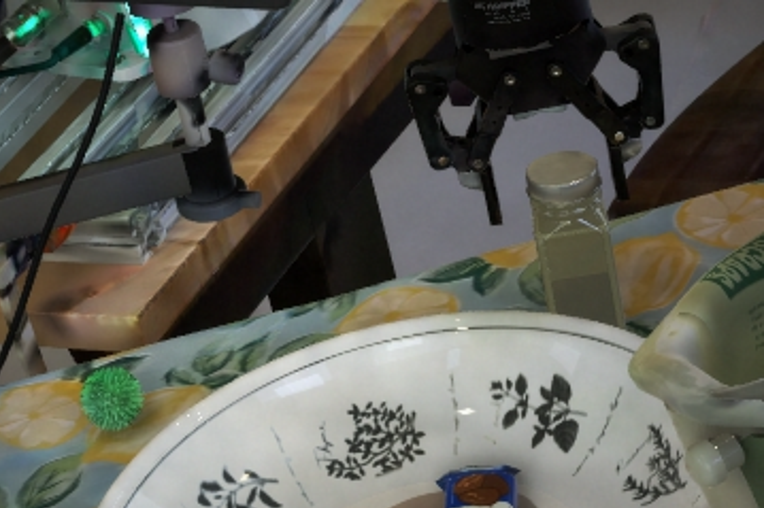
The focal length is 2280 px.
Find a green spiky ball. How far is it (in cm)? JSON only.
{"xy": [122, 396], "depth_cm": 136.4}
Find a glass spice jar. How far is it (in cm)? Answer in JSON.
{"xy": [590, 262], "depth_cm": 130.4}
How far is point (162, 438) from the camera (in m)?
1.240
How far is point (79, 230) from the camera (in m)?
1.540
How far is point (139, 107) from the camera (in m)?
1.667
